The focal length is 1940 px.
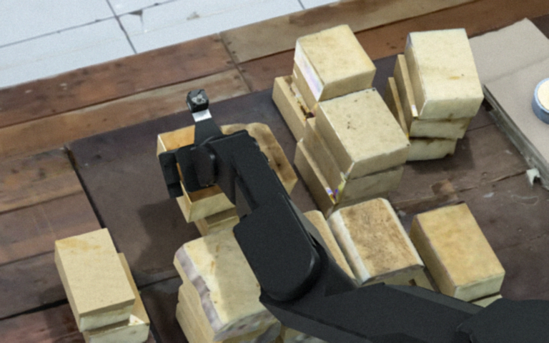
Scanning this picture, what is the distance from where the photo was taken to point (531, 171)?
10.142ft

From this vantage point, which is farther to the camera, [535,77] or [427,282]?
[535,77]

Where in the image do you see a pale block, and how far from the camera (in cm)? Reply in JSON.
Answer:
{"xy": [449, 78], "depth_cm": 302.0}

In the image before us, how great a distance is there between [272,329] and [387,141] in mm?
382

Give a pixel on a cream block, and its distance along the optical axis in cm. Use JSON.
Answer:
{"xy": [327, 53], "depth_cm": 302.8}

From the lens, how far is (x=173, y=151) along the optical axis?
2779 mm

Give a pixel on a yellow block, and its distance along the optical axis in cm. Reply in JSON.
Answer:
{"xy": [452, 258], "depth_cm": 279.9}

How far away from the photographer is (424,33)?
3.075m

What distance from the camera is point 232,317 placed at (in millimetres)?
2640

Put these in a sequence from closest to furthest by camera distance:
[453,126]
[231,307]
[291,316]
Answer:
1. [291,316]
2. [231,307]
3. [453,126]

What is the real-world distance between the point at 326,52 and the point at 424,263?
0.394 metres

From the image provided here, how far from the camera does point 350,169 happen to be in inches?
114.76

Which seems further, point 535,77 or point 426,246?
point 535,77

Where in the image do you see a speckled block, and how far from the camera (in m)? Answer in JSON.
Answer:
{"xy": [367, 119], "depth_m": 2.950}

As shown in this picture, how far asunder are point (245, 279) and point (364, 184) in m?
0.352

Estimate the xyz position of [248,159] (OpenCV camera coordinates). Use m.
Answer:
(-0.035, -0.016, 2.627)

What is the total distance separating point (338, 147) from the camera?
2935 millimetres

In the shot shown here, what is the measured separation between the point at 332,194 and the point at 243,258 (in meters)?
0.318

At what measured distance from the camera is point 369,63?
302.4cm

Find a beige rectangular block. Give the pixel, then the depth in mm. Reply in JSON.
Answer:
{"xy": [382, 179], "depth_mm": 2963}

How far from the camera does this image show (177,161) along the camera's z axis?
2767mm

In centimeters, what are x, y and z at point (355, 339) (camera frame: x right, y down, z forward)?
(9.8, 20.2, 233.6)
